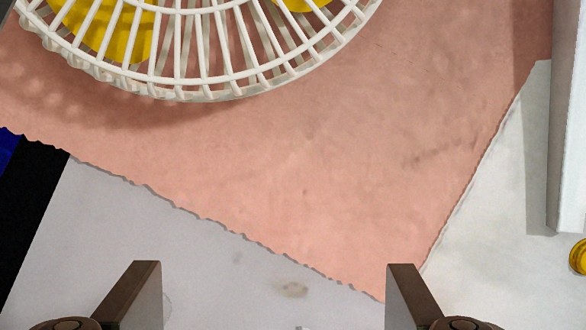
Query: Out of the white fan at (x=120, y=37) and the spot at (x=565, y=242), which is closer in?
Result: the white fan at (x=120, y=37)
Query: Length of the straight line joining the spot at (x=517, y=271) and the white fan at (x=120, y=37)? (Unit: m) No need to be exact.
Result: 0.20m
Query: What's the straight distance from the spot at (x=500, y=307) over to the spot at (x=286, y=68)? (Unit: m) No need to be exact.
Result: 0.16m
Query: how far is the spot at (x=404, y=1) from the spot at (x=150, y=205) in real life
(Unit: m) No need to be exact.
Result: 0.14m
